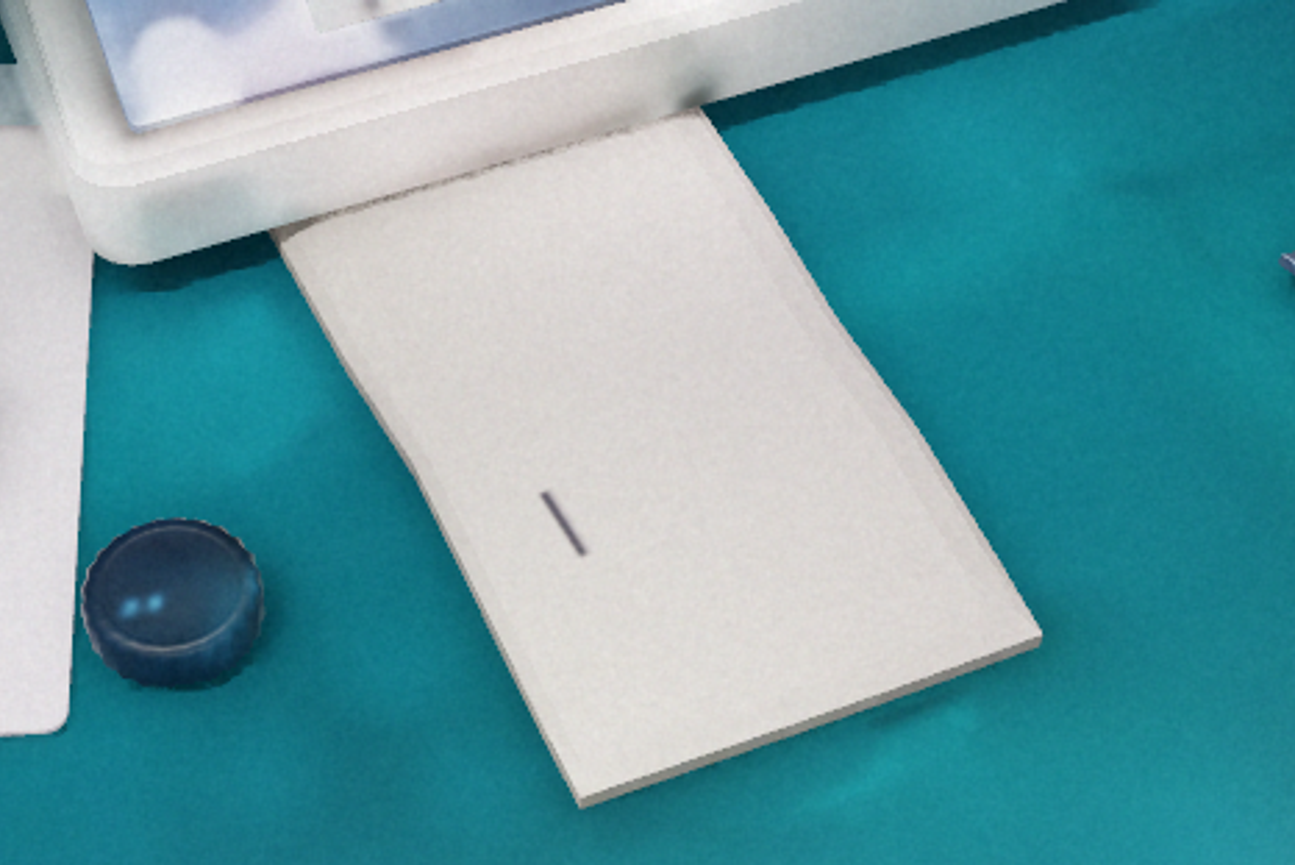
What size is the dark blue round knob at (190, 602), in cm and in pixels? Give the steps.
Real span ≈ 3.2 cm
Edge pixels: (84, 602), (263, 602)
Span in pixels = 263 - 84 = 179 px
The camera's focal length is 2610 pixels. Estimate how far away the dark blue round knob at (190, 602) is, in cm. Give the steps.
Distance from the camera = focal length × real span / span in pixels = 2610 × 3.2 / 179 = 46.7 cm
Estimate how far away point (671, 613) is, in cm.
47.2
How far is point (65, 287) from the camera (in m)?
0.519
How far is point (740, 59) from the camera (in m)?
0.538
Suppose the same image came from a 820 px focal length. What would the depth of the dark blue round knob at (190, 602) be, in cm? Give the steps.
Distance from the camera = focal length × real span / span in pixels = 820 × 3.2 / 179 = 14.7 cm
